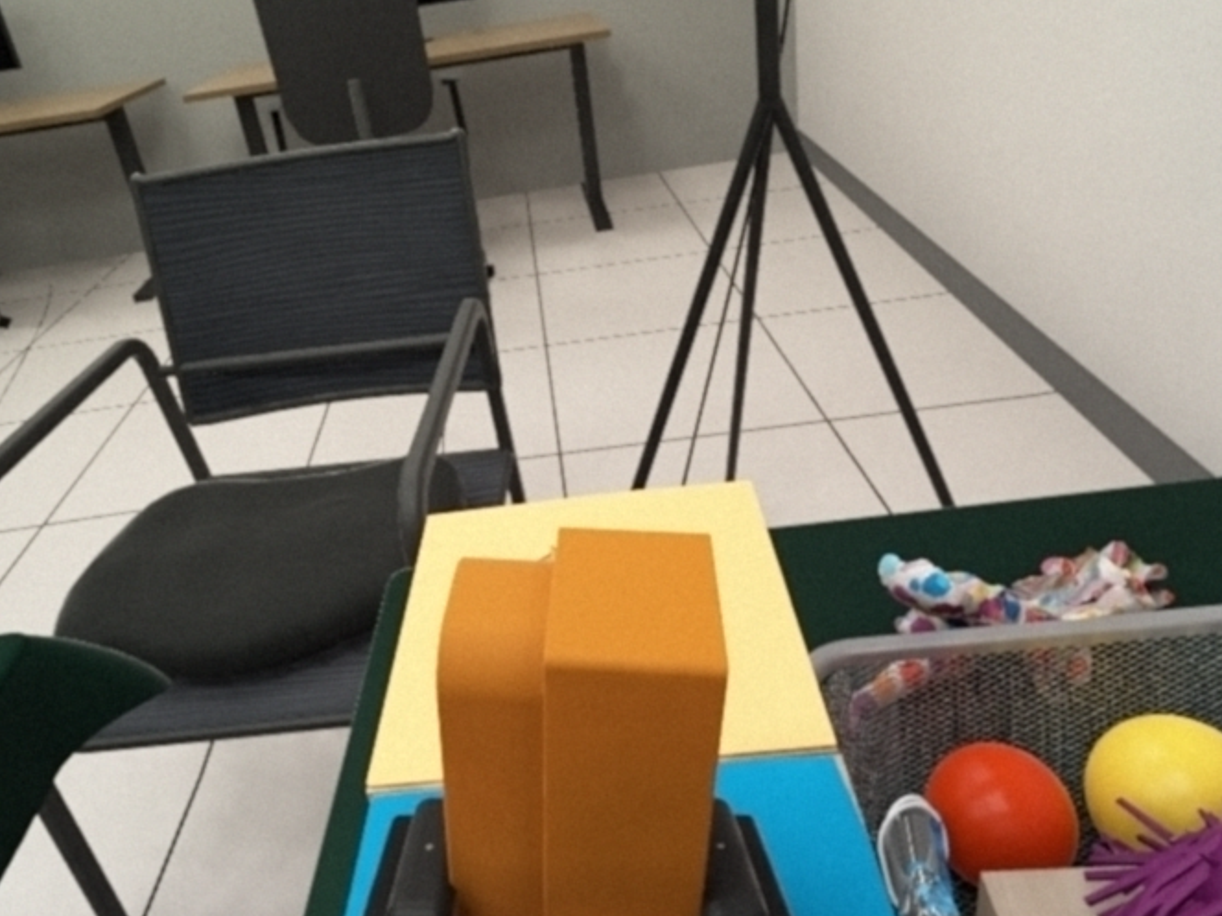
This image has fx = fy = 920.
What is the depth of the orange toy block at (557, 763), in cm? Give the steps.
Real size ~ 4.0 cm
Edges: (440, 763), (718, 763)
Apparent size = 718 - 440 = 278 px
Depth = focal length * real size / apparent size = 920 * 4.0 / 278 = 13.2 cm
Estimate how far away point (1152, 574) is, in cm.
42.3
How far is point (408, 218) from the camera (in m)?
1.236
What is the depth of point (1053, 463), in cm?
181.3
